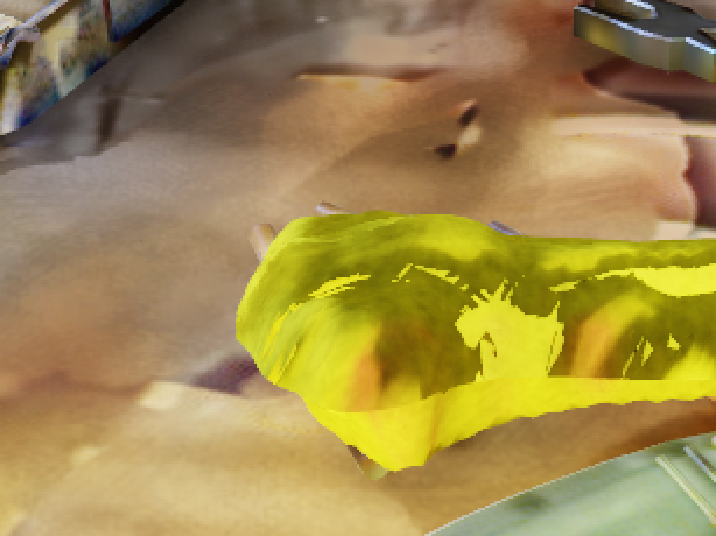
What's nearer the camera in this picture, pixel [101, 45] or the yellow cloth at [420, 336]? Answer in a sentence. The yellow cloth at [420, 336] is in front.
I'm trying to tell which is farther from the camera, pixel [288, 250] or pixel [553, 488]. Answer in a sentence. The farther one is pixel [288, 250].
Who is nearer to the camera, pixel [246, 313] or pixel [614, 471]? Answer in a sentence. Pixel [614, 471] is closer.
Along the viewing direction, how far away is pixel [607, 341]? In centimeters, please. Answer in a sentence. It's about 55.2 cm away.
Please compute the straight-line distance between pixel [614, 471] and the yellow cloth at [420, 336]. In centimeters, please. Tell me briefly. Straight line: 7.8 cm.
